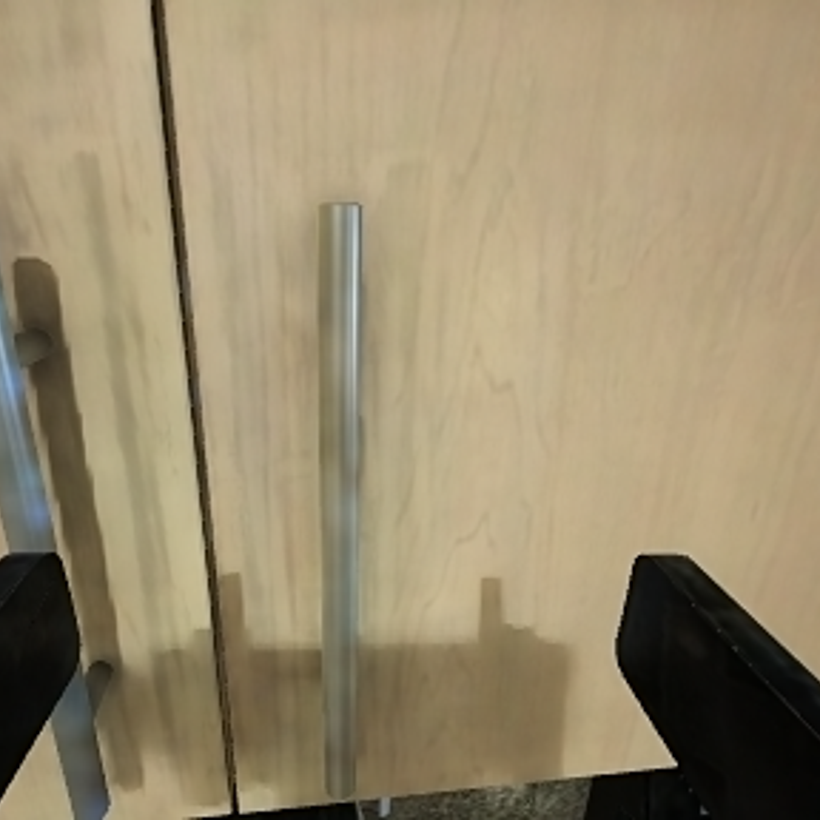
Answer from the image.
**How distant is the spot at pixel [138, 388] from the gripper fingertips? Use a full sentence.**
The spot at pixel [138, 388] is located 105 mm from the end effector's fingertips.

**How distant is the spot at pixel [337, 266] from the gripper fingertips? Use a full sentence.**
The spot at pixel [337, 266] is located 72 mm from the end effector's fingertips.

